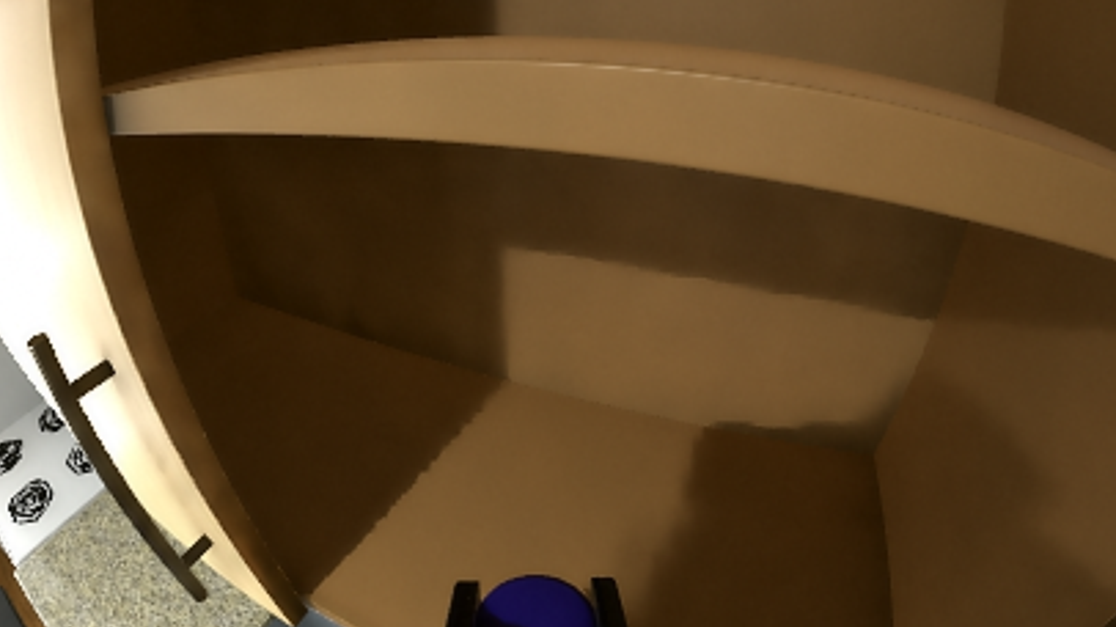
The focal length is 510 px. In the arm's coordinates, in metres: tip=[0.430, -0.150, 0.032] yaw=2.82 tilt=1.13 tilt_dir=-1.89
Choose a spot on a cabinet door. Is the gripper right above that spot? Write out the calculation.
Cabinet door: at (37, 133)
Where the gripper would land: (534, 615)
Offset right in the image ≈ -0.204 m
Offset up in the image ≈ 0.083 m
Image right, in the arm's axes = (cos(yaw), sin(yaw)) = (cos(2.82), sin(2.82)) = (-0.949, 0.316)
Image up, in the arm's axes = (-sin(yaw), cos(yaw)) = (-0.316, -0.949)
Move = offset right × image right + offset up × image up = -0.204 × (-0.949, 0.316) + 0.083 × (-0.316, -0.949) = (0.167, -0.143) m
New position = tip + move = (0.430, -0.150) + (0.167, -0.143) = (0.597, -0.293) m
Distance to move = √(0.167² + (-0.143)²) = 0.220 m
Lined up (within 0.02 m)? 0.220 ≥ 0.02, so no
